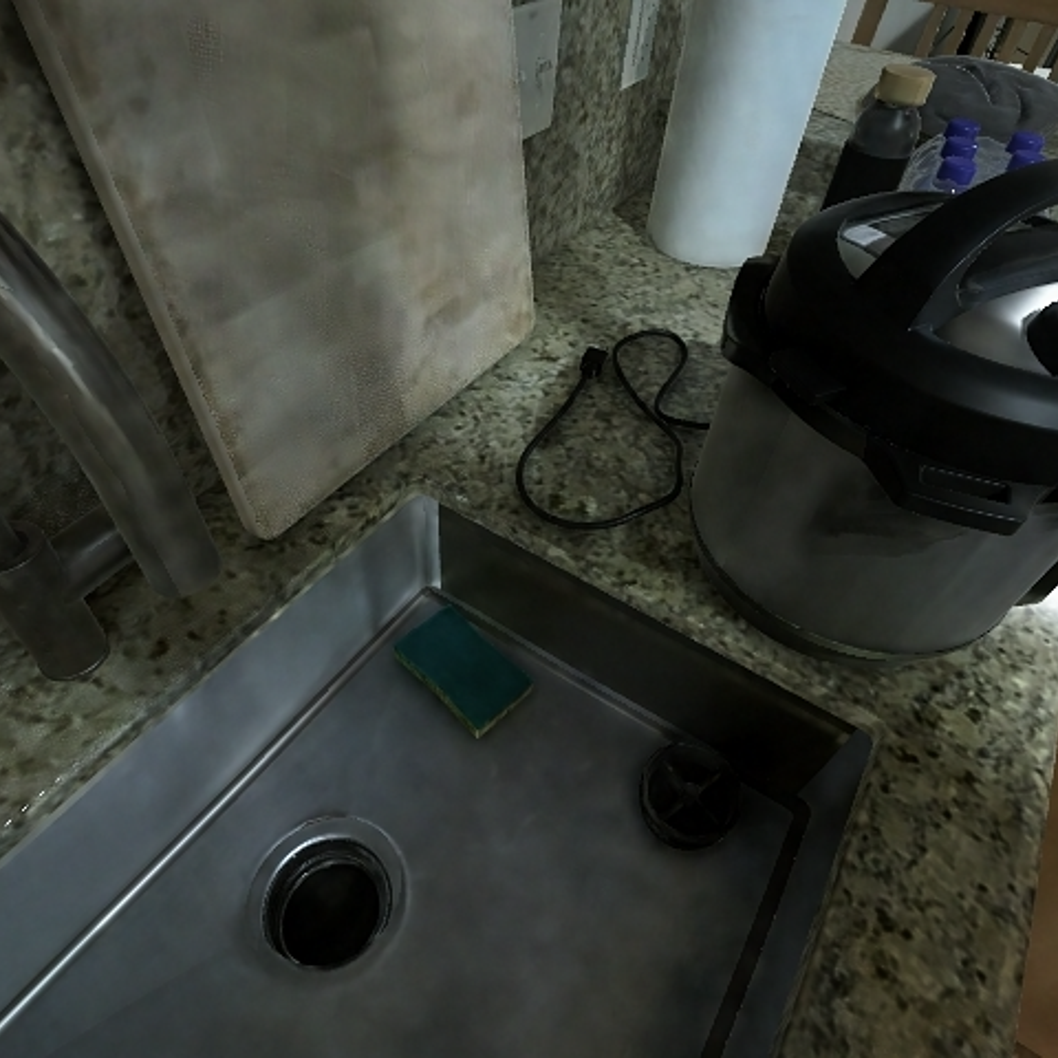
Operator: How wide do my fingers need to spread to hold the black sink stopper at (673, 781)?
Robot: 0.082 metres
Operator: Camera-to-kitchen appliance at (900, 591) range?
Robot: 0.429 metres
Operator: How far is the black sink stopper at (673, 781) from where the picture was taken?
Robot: 0.591 metres
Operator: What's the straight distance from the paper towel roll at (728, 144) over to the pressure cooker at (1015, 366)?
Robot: 0.559 metres
